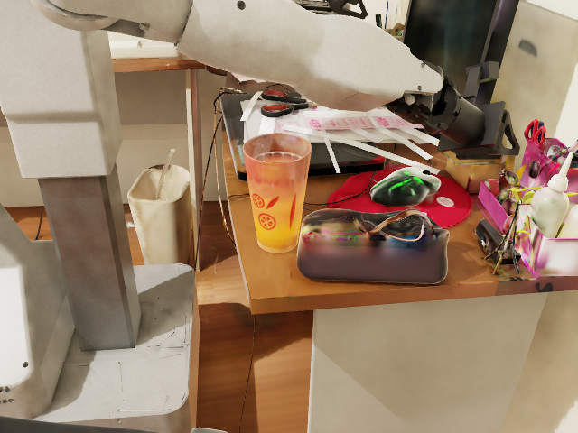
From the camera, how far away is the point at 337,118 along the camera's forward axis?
1.06m

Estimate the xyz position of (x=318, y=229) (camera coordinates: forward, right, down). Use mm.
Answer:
(676, 36, 16)

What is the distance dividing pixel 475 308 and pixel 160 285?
2.926 feet

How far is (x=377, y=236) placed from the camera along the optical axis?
66.6 cm

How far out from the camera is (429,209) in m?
0.85

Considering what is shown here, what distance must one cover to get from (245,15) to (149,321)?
0.92 m

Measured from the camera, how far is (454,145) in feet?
2.71

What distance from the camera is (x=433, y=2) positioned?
3.599ft

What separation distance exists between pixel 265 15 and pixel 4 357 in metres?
0.84

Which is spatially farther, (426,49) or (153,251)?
(153,251)

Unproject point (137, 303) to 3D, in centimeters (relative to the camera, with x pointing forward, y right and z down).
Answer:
(131.9, -35.8, 20.6)

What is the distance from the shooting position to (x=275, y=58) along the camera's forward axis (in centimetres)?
63.8

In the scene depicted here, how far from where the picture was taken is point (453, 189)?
2.956ft

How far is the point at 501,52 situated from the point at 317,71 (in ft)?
1.18

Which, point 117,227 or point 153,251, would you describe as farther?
point 153,251

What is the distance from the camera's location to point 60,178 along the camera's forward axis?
102.2cm

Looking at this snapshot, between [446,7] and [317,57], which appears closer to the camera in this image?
[317,57]
